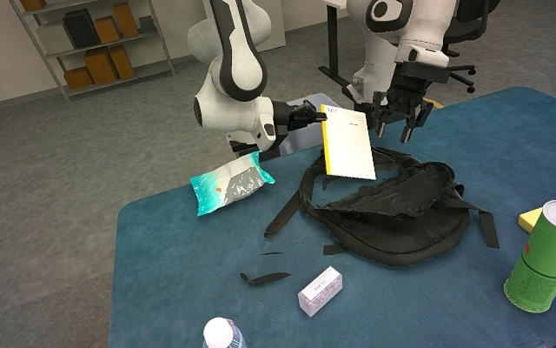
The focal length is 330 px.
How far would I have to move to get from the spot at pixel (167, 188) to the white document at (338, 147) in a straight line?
167.0 centimetres
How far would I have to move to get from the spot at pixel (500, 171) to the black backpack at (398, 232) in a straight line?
38.1 centimetres
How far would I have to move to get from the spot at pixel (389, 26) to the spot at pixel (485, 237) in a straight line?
49.3 centimetres
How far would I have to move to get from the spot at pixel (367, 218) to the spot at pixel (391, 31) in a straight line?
41.6 centimetres
